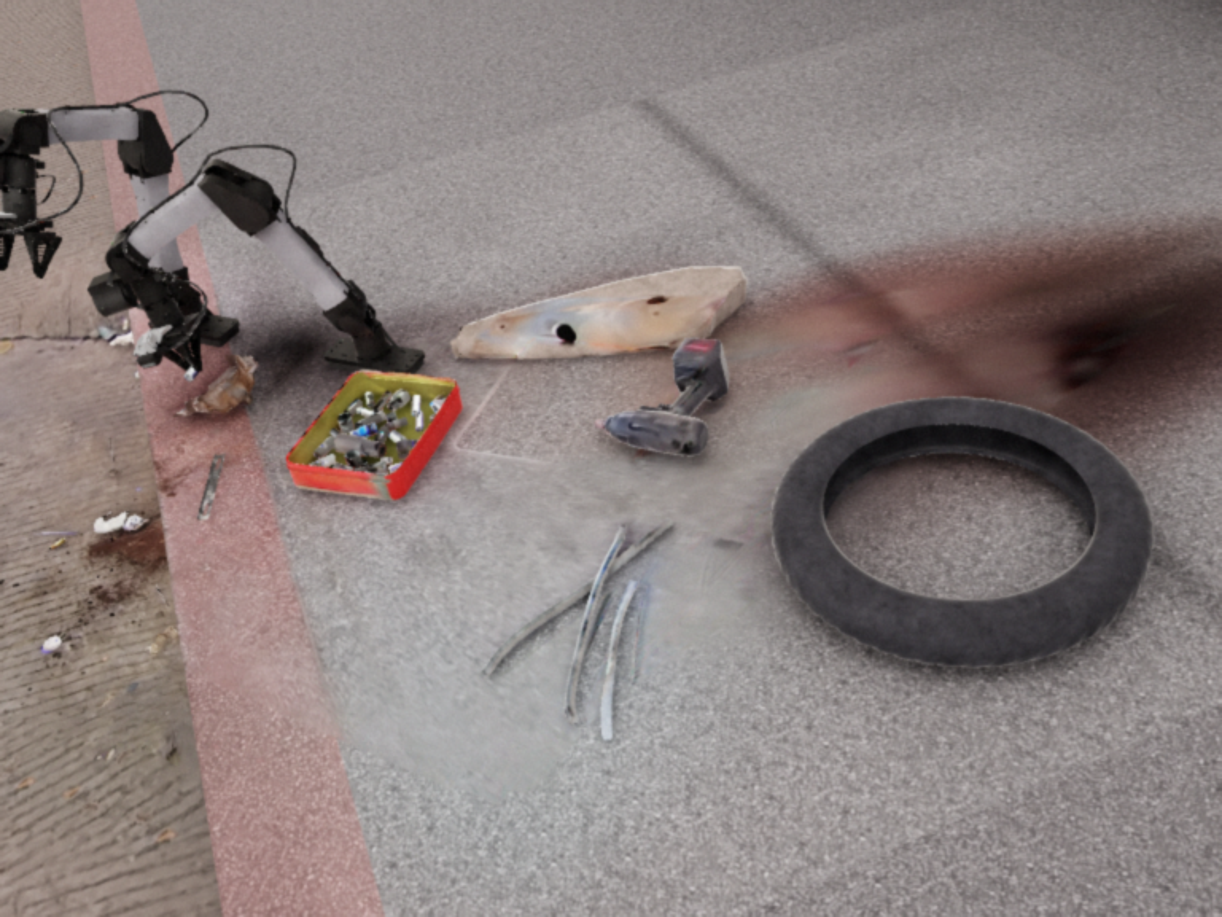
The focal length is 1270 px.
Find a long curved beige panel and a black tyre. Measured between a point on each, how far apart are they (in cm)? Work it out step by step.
Long curved beige panel: at (688, 296), depth ≈ 238.0 cm
Black tyre: at (934, 636), depth ≈ 165.1 cm
Gap in the image plane ≈ 60.3 cm
Depth gap = 238.0 − 165.1 = 72.9 cm
Straight-line distance = √(gap in the image plane² + depth gap²) = √(60.3² + 72.9²) = 94.6 cm
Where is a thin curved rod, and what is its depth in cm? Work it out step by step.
Position in the image: (486, 671)
Opposite edges: (482, 670), (596, 575)
Span in pixels = √((596 − 482)² + (670 − 575)²) = 148 px
True span ≈ 22.9 cm
Depth = focal length × true span / span in pixels = 1270 × 22.9 / 148 = 196.5 cm
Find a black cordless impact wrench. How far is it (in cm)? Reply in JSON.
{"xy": [699, 384], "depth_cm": 218.8}
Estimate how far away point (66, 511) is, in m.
2.548
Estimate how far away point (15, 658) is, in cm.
221.0
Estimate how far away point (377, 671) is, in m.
1.835
